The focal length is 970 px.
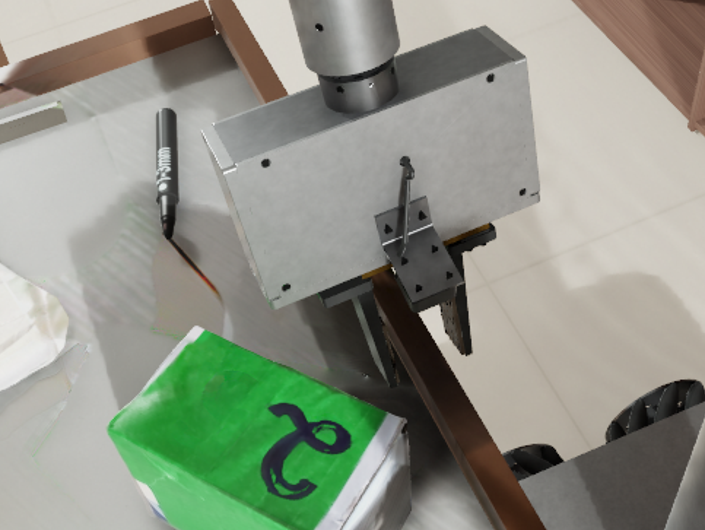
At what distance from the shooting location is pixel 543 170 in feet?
6.565

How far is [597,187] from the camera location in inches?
76.99

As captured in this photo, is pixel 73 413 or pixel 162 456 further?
pixel 73 413

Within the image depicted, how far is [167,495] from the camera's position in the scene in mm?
506

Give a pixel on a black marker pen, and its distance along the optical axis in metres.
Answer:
(167,210), 0.677 metres

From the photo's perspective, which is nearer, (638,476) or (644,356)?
(638,476)

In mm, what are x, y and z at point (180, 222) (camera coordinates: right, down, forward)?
(-121, -30, 688)

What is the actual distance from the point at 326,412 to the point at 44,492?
20.2 centimetres

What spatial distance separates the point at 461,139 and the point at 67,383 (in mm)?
311

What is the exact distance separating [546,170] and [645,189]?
203 millimetres

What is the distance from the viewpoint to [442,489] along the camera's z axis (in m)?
0.543

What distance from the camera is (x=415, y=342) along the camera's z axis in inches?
22.84

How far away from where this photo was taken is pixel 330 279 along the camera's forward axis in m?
0.474

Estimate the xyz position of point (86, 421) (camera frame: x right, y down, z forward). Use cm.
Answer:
(-16.2, 9.6, 59.9)

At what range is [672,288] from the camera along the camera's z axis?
5.865 feet

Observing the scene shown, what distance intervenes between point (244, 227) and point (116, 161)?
1.061 feet

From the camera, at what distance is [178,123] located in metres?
0.749

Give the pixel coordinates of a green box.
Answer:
[196, 451]
